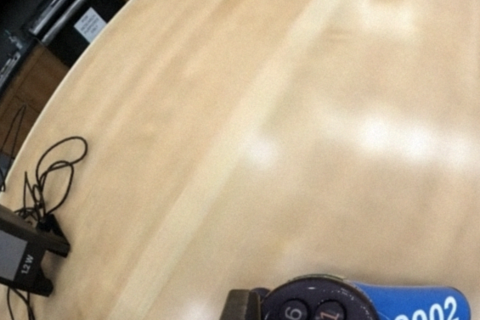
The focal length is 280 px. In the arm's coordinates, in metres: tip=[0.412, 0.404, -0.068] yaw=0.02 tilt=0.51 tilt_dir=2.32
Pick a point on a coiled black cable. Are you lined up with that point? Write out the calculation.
Coiled black cable: at (24, 216)
Spot straight below the gripper: (258, 313)
Error right in the picture ≈ -0.305 m
Error up in the picture ≈ 0.045 m
Picture right, in the arm's axes = (cos(yaw), sin(yaw)) = (cos(0.02), sin(0.02)) = (1.000, 0.020)
Picture up, in the arm's axes = (-sin(yaw), cos(yaw)) = (-0.020, 1.000)
Move = error right * picture right + error up * picture up = -0.305 * (1.000, 0.020) + 0.045 * (-0.020, 1.000) = (-0.306, 0.039) m
Goal = tip + move = (0.412, 0.404) + (-0.306, 0.039) = (0.106, 0.443) m
Length of the move = sqrt((-0.306)^2 + 0.039^2) = 0.308 m
Lined up (within 0.02 m)? 0.308 >= 0.02, so no
